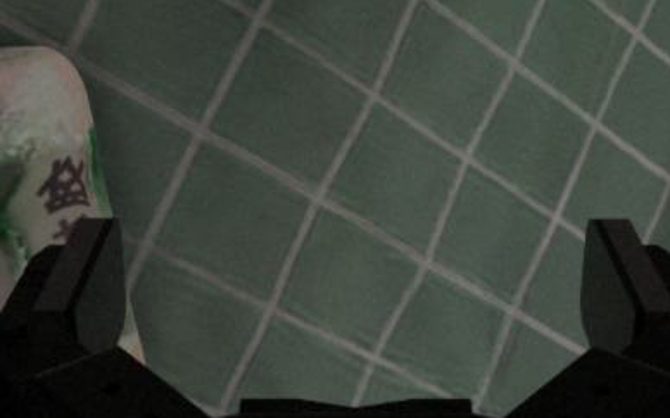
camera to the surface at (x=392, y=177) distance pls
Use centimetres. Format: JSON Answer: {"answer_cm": 38.7}
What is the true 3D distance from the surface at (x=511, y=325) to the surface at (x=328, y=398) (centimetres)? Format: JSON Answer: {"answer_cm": 7.9}
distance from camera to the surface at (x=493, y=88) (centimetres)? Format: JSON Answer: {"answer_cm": 40.4}
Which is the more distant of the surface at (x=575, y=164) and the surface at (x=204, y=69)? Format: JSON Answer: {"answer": "surface at (x=575, y=164)"}
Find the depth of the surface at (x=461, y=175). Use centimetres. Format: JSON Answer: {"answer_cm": 40.3}
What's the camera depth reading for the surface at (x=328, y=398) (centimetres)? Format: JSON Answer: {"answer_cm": 38.8}
